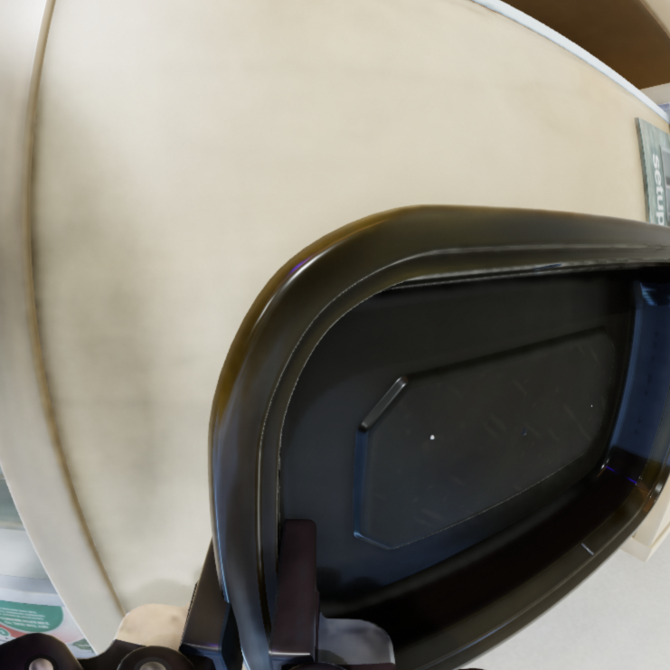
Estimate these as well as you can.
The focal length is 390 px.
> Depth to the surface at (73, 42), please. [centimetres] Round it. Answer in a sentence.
The surface at (73, 42) appears at a camera distance of 6 centimetres.
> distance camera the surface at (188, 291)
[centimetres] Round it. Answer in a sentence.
Along the camera's viewing axis, the surface at (188, 291) is 9 centimetres out.
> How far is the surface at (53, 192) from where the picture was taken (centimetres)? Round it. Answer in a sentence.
Along the camera's viewing axis, the surface at (53, 192) is 7 centimetres out.
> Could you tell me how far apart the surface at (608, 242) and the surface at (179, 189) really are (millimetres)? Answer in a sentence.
The distance separating the surface at (608, 242) and the surface at (179, 189) is roughly 102 millimetres.
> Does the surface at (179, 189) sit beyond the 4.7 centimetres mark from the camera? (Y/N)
Y
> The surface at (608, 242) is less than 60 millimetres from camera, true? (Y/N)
N
